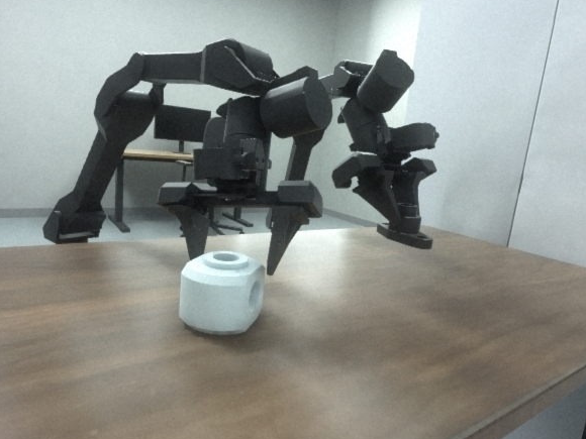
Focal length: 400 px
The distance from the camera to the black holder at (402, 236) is 0.546 metres.
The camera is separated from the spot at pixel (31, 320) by 0.391 metres.
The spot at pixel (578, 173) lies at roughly 0.902 metres from the camera.
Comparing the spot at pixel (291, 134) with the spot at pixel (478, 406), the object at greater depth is the spot at pixel (291, 134).
